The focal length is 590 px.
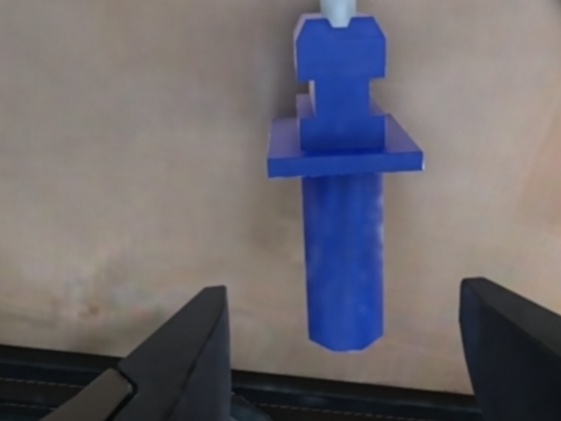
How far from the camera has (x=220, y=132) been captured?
0.149 metres

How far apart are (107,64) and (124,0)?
0.016 metres

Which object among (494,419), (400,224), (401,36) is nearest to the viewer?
(494,419)

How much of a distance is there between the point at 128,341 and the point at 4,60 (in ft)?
0.293

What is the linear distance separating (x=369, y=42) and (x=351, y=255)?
0.141 ft

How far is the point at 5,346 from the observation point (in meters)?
0.184

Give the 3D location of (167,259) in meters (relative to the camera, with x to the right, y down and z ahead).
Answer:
(-0.031, 0.013, 0.169)

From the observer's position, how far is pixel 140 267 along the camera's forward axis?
0.171 meters

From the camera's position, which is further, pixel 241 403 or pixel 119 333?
pixel 119 333

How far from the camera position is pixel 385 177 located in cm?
15.6

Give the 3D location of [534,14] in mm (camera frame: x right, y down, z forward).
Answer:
(59, -46, 133)

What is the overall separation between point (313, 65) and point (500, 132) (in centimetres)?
6.4

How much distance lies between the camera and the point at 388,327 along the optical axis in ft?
0.602

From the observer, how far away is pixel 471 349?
10.1cm

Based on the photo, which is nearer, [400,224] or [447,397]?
[400,224]

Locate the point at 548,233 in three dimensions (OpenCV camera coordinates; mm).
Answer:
(76, 6, 166)

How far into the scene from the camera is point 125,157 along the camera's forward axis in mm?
153

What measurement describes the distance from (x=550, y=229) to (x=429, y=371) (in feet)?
0.201

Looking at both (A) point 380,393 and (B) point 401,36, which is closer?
(B) point 401,36

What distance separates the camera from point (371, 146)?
11.6cm

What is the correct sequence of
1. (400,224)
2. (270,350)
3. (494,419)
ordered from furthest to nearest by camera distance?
1. (270,350)
2. (400,224)
3. (494,419)

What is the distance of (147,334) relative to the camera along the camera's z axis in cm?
18.4
